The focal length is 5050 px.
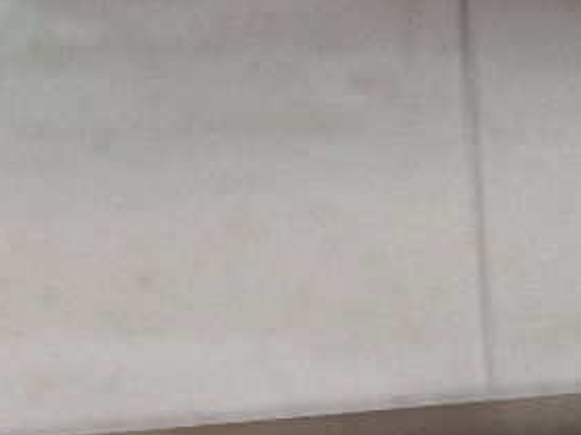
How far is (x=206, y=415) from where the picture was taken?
0.708 m

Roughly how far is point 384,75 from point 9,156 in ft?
0.187

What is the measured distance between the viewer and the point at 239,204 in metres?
0.733

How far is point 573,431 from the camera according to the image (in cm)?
71.0

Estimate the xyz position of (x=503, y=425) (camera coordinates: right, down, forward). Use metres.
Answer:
(0.030, 0.029, 0.709)

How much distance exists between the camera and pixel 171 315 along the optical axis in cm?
71.9

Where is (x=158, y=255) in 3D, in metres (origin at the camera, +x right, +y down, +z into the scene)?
(-0.019, 0.006, 0.727)

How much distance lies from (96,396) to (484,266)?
0.058 meters

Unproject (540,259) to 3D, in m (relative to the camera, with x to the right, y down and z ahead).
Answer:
(0.035, 0.006, 0.717)

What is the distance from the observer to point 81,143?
0.747 m

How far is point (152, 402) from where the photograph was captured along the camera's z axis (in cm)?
71.0

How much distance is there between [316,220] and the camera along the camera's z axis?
0.728 m

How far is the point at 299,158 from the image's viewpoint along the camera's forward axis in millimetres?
738

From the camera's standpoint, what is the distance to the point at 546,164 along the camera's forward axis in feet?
2.395
